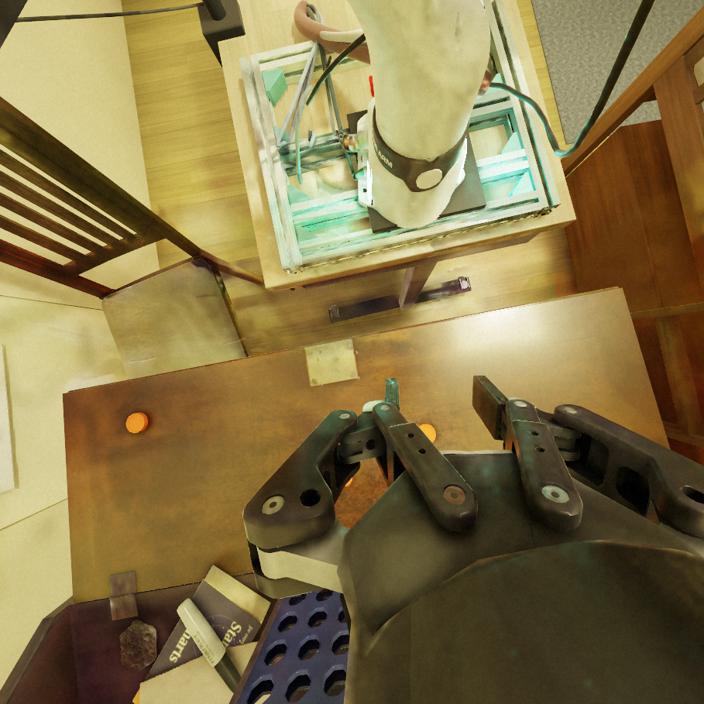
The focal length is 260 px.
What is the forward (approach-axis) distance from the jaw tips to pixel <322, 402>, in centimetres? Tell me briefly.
22.5 centimeters or so.
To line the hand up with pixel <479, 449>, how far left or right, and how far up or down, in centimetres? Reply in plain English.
11.6 centimeters right and 19.2 centimeters down in the end effector's frame.
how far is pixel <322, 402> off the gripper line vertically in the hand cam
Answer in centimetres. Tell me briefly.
12.7 centimeters down.
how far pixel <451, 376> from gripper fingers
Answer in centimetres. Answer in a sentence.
That's about 26.2 centimeters.
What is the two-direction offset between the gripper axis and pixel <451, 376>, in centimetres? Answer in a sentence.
To center pixel <451, 376> on the tool axis, the gripper moves 7.4 centimeters right and 8.4 centimeters down.
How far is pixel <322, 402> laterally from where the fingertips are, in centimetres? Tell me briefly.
Estimate: 13.5 centimeters left.
